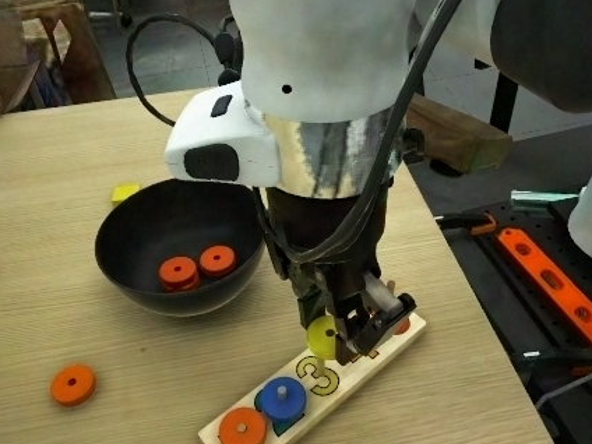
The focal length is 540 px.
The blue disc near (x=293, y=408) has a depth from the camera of four hundred thirty-three millimetres.
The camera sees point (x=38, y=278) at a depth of five hundred eighty-seven millimetres.
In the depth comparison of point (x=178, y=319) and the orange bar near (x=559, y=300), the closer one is point (x=178, y=319).
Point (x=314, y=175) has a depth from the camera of two hundred seventy-one millimetres.
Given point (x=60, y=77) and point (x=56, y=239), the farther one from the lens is point (x=60, y=77).
